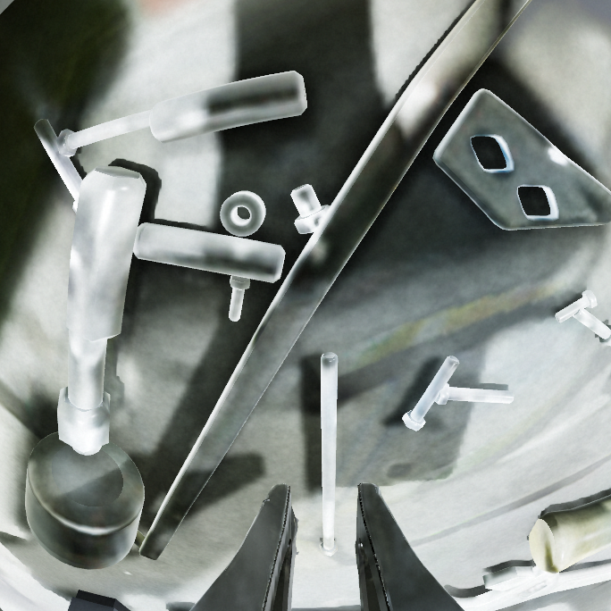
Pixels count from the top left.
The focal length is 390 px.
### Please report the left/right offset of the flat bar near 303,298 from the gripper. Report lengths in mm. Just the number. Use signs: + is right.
-4

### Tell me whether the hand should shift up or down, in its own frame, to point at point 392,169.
up

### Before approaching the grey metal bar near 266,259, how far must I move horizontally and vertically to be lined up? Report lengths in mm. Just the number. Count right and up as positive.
-12, 60

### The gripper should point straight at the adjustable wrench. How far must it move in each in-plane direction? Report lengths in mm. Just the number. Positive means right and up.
116, -126

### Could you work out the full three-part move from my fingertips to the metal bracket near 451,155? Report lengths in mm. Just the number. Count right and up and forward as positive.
29, 84, 20

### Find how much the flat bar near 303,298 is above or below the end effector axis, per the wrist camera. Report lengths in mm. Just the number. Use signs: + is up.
52

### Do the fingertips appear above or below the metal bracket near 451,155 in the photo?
below

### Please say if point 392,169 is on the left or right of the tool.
right

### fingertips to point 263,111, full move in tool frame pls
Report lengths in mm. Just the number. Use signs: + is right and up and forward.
-11, 92, 17

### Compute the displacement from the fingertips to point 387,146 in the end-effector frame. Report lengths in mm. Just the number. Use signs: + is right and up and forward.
13, 85, 15

